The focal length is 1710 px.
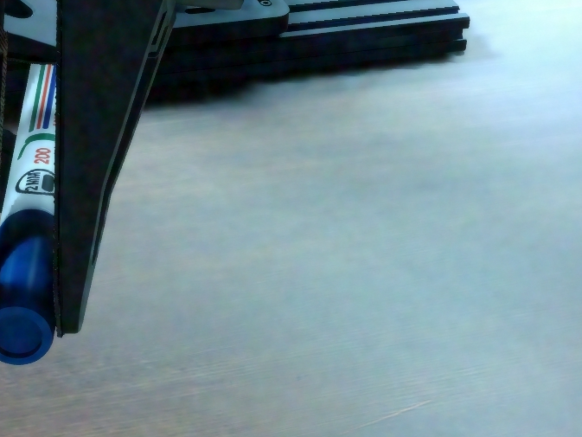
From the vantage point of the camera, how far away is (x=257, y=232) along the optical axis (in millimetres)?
753

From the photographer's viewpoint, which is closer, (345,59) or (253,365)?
(253,365)

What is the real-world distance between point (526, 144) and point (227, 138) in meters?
0.146

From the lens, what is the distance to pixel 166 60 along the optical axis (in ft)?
2.784

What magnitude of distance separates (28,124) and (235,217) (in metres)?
0.359

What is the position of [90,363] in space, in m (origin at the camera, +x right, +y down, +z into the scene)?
(-0.078, 0.056, 0.667)

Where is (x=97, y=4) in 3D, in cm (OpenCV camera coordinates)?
(-3.6, -3.9, 31.6)

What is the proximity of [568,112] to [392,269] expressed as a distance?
0.582 feet

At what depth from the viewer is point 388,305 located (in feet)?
2.341

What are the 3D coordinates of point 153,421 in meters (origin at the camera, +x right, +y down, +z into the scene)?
(-0.051, 0.076, 0.640)

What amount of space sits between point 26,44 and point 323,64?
0.492m

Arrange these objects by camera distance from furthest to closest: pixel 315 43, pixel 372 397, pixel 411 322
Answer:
pixel 315 43, pixel 411 322, pixel 372 397

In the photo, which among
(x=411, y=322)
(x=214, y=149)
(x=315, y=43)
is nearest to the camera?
(x=411, y=322)

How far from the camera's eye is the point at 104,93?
322mm

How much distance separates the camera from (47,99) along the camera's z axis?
1.360 ft

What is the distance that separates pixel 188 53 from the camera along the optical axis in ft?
2.792

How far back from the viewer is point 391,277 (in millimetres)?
731

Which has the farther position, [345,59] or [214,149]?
[345,59]

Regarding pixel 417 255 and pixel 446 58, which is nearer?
pixel 417 255

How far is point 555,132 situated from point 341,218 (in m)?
0.141

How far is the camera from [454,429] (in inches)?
25.53

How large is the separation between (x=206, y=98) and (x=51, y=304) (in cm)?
51.4

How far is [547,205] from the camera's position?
31.05 inches
